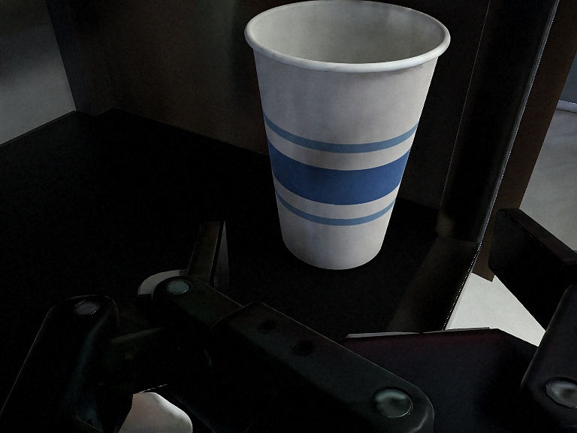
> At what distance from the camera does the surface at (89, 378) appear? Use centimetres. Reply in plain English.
As far as I can tell, the surface at (89, 378) is 8.8cm from the camera.
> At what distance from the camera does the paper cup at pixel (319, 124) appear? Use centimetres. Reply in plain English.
As far as I can tell, the paper cup at pixel (319, 124) is 19.9cm from the camera.
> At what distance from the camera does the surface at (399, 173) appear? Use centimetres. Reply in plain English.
As far as I can tell, the surface at (399, 173) is 23.0cm from the camera.
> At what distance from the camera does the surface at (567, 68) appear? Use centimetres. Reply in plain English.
As far as I can tell, the surface at (567, 68) is 23.3cm from the camera.
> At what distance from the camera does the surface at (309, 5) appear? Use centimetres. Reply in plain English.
As far as I can tell, the surface at (309, 5) is 24.4cm from the camera.
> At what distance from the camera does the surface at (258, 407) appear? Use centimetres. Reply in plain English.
As far as I can tell, the surface at (258, 407) is 9.8cm from the camera.
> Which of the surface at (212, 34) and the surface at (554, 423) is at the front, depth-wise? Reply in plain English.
Looking at the surface at (212, 34) and the surface at (554, 423), what sits nearer the lens is the surface at (554, 423).
